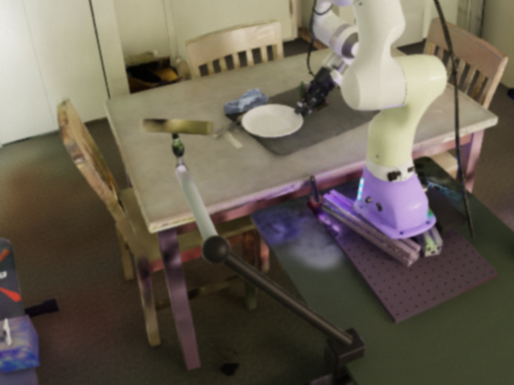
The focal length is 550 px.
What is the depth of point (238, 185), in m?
1.56
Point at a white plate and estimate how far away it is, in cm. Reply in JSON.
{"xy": [269, 119], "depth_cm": 180.3}
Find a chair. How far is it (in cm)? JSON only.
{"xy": [121, 203], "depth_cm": 209.9}
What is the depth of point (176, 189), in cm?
157.6
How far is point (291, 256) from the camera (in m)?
1.33
